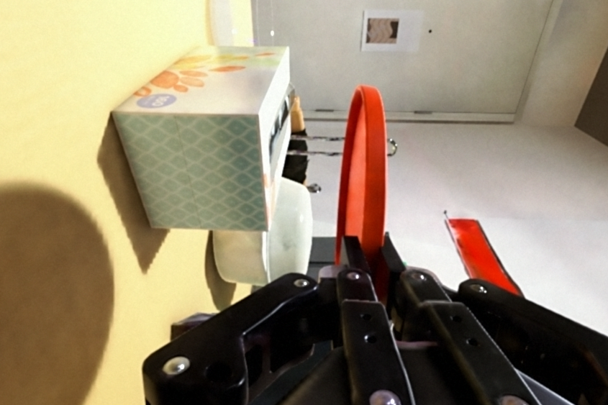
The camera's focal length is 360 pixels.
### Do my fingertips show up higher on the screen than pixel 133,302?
yes

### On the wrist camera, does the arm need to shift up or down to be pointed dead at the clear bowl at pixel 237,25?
up

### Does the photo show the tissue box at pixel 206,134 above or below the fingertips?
above

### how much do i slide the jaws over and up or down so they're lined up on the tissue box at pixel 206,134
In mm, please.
left 108, then up 39

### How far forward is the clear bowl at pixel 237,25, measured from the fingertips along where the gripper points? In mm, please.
398

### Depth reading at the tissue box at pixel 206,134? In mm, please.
288

